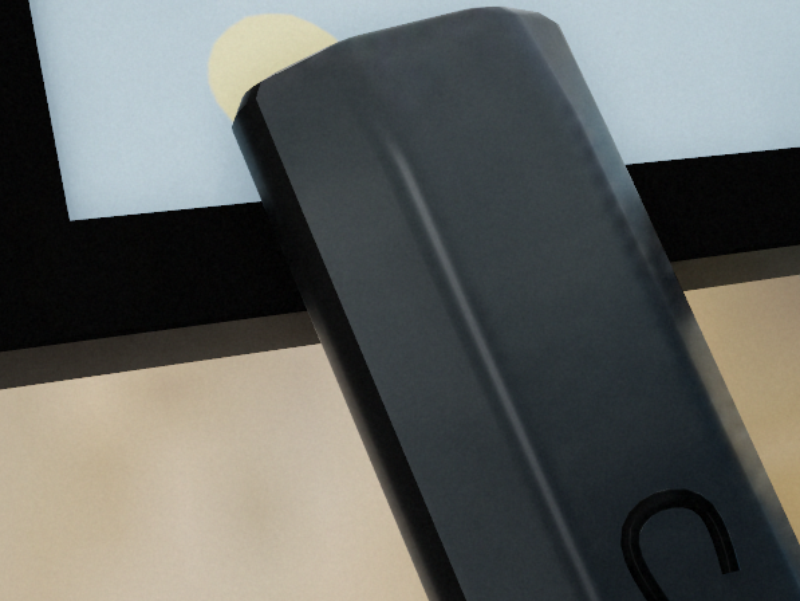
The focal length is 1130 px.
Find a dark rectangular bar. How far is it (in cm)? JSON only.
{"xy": [611, 581], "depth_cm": 12.0}
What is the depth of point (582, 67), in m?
0.165
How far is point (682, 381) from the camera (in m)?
0.129
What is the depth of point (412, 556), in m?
0.131
